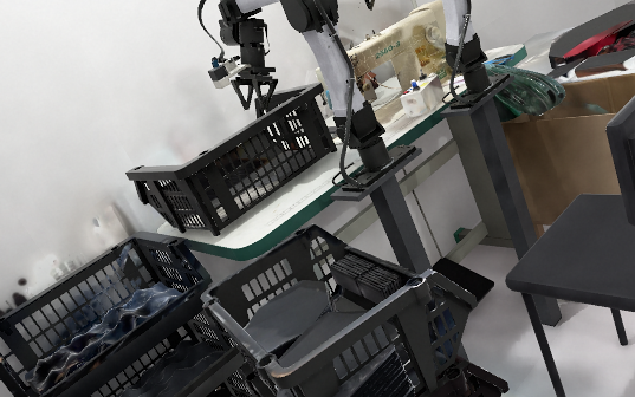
The range from the camera to the black crate at pixel (x=194, y=192) is 1.4 meters.
The spot at pixel (x=51, y=174) is at a depth of 1.5 meters.
Of the spot at pixel (x=216, y=317) and the spot at pixel (x=487, y=189), the one farther from the camera is the spot at pixel (x=487, y=189).
Subtracting the depth of the spot at pixel (x=4, y=279) from that of the spot at pixel (x=287, y=76) gives 0.5 meters.
